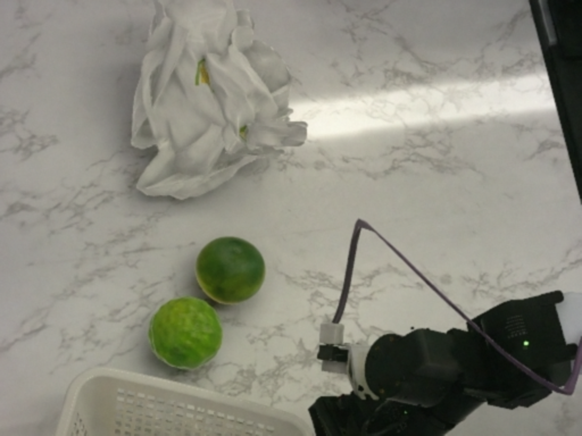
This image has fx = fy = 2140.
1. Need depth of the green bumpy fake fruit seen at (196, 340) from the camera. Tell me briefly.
Estimated at 2.20m.
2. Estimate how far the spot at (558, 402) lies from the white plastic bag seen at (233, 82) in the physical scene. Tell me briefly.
0.48m
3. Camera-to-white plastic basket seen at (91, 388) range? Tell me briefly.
About 2.14m from the camera.
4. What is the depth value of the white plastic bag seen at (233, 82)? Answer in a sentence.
I'd say 2.27m.
